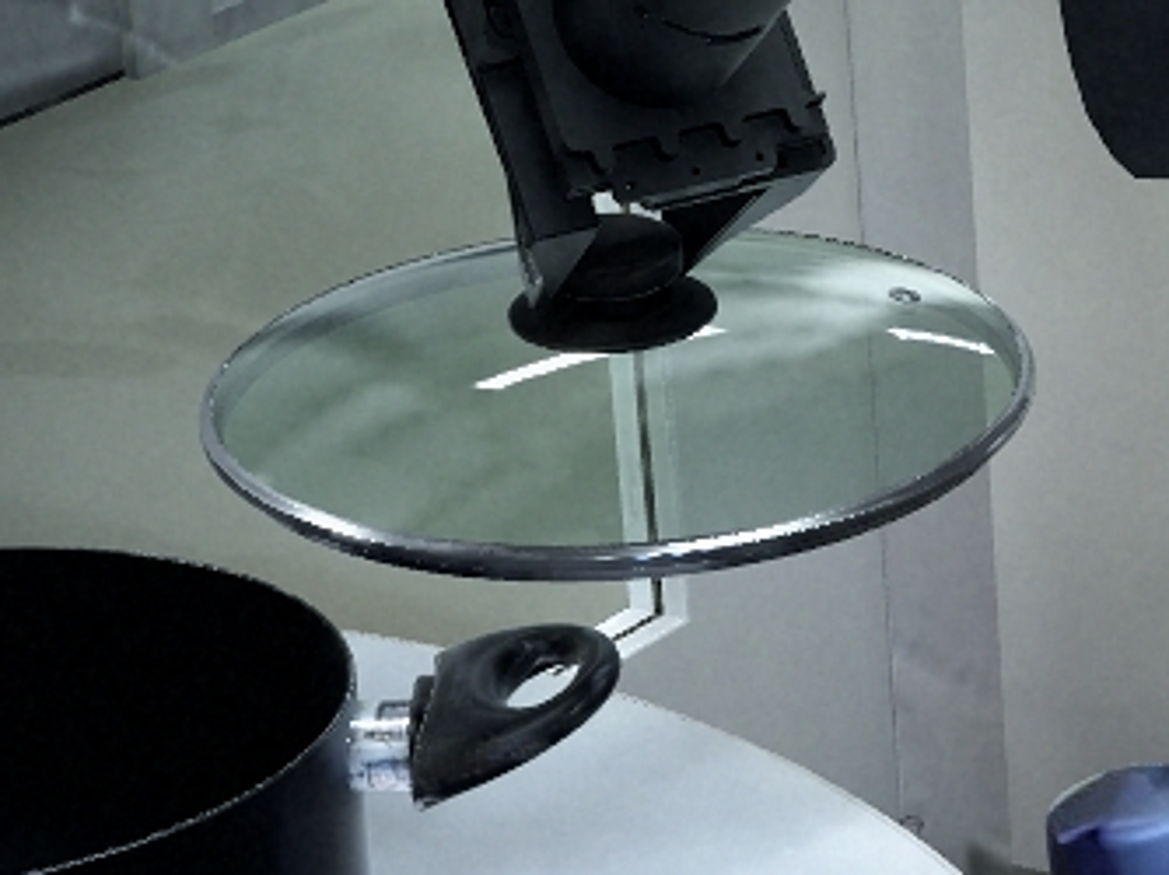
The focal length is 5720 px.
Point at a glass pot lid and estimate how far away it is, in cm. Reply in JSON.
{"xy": [754, 362], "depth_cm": 165.7}
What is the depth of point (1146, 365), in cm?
301.5
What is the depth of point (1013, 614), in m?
3.125
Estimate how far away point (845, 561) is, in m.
2.994
